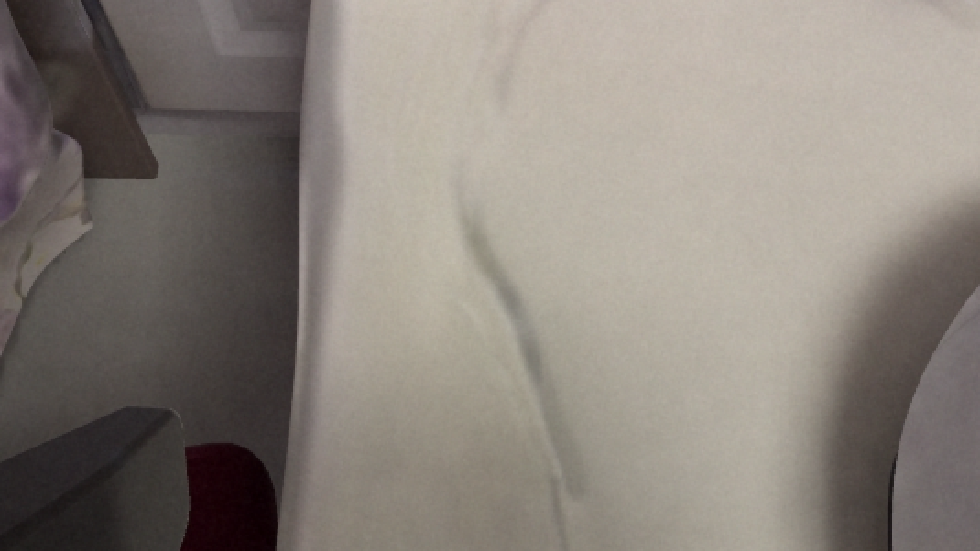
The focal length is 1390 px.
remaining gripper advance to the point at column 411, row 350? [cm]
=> approximately 26.2 cm
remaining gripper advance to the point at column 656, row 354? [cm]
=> approximately 26.4 cm
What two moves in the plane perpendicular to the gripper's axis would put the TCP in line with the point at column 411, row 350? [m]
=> left: 0.068 m and down: 0.111 m
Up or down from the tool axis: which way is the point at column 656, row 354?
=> down
